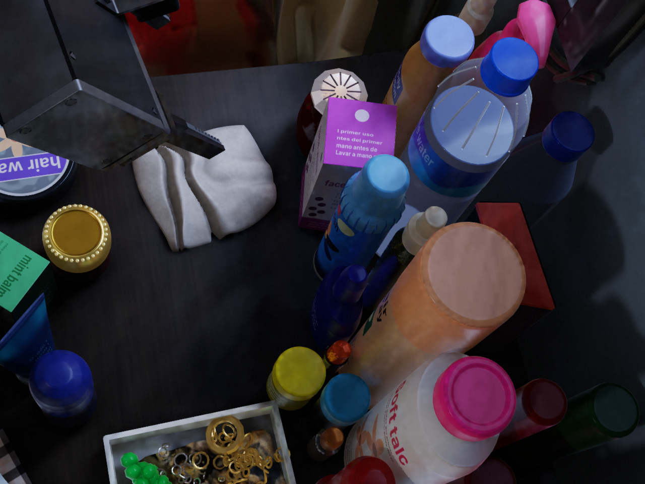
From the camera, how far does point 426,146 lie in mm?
622

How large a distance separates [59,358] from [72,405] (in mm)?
33

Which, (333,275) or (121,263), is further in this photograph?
(121,263)

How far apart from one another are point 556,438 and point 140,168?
1.322 ft

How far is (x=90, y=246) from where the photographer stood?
2.256 ft

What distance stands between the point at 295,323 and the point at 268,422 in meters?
0.09

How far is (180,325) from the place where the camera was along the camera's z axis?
0.74 m

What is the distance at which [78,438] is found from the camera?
2.278 ft

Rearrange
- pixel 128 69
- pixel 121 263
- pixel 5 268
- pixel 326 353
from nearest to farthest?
pixel 128 69
pixel 5 268
pixel 326 353
pixel 121 263

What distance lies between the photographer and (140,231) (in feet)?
2.50

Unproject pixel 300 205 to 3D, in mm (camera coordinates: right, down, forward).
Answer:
(-19, -31, 786)

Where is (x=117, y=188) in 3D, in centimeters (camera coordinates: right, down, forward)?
(-17.5, -4.6, 77.3)

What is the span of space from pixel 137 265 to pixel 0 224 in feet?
0.38

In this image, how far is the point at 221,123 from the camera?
81.3cm

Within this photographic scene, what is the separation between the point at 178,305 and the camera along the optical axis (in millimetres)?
746

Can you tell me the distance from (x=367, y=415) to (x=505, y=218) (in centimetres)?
17.8

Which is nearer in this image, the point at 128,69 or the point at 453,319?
the point at 128,69

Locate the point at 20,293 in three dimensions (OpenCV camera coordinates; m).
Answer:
(-0.215, 0.036, 0.644)

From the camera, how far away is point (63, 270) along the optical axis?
0.71 meters

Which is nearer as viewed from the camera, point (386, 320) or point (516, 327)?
point (386, 320)

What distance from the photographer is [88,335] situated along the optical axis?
724mm

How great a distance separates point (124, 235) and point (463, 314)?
13.85 inches

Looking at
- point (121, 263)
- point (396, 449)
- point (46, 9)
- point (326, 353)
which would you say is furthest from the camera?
point (121, 263)
